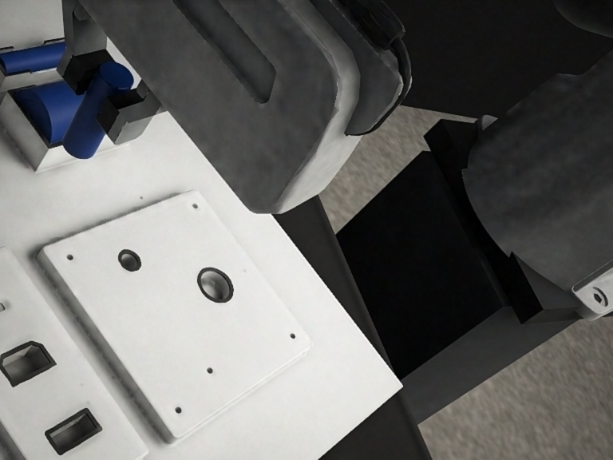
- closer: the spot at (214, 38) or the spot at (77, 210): The spot at (214, 38).
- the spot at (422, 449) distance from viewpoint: 508 millimetres.
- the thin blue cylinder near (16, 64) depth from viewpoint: 469 millimetres.
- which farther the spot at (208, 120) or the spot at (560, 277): The spot at (560, 277).
